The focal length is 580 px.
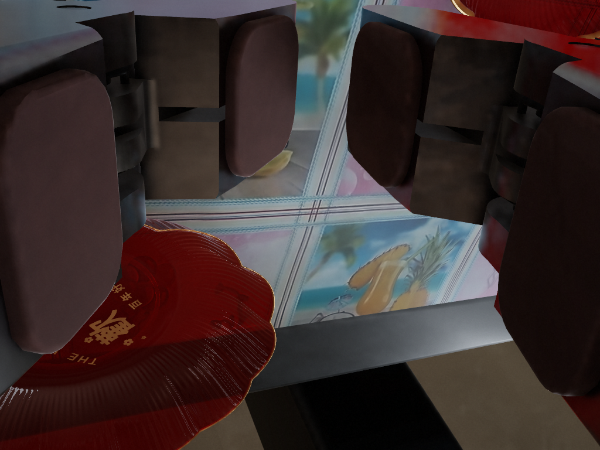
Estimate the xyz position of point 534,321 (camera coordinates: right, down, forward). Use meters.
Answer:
(0.028, 0.011, 0.069)

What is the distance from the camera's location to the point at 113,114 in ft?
0.29

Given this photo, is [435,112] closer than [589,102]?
No

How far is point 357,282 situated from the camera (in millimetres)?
415

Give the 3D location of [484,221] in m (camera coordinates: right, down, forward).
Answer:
(0.032, -0.001, 0.101)

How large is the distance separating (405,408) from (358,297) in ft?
0.67

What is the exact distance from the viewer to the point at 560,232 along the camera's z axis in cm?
6.4

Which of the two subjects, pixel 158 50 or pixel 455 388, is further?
pixel 455 388

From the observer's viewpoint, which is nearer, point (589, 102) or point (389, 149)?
point (589, 102)

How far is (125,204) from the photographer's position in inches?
3.77

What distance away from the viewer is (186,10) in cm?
10.5

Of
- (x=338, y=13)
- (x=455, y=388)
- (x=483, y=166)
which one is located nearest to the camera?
(x=483, y=166)

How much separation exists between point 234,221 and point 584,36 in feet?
0.70

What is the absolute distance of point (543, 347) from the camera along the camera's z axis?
0.07m

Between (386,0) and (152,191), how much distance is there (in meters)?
0.21

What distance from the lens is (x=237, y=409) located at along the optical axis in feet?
4.17

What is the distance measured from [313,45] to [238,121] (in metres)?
0.19

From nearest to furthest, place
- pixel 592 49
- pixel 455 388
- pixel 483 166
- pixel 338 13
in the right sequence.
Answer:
pixel 592 49 → pixel 483 166 → pixel 338 13 → pixel 455 388

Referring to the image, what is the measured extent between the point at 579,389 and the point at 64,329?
56 millimetres

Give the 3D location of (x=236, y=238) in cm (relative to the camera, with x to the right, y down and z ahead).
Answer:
(-3.7, 0.8, 34.2)

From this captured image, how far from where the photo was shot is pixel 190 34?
0.10m

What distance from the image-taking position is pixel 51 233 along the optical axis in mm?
61
